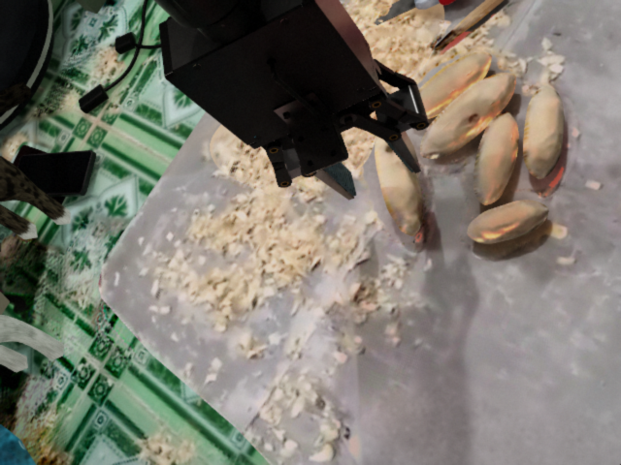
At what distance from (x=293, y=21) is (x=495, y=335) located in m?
0.284

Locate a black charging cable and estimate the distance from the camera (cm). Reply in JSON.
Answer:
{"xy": [90, 103], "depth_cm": 126.2}

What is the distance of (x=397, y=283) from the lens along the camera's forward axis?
1.875ft

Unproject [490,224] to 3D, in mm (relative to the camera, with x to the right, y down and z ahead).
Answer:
(134, -6, 527)

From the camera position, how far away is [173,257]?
0.691m

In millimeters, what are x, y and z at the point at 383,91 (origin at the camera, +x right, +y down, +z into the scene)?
(46, -88, 441)

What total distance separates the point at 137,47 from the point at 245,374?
84.2 centimetres

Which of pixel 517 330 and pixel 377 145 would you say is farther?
pixel 377 145

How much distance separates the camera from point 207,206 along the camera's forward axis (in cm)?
69.2

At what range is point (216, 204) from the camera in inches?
27.05

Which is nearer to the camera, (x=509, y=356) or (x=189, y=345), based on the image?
(x=509, y=356)

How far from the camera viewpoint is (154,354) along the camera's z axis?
2.174 feet

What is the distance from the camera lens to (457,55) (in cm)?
61.5

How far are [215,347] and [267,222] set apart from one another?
12.3cm

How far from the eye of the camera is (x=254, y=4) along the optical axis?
1.183 feet

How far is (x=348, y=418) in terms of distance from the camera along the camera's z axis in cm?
55.3

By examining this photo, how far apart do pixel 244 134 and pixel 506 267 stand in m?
0.230

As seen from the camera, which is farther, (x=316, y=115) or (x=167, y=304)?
(x=167, y=304)
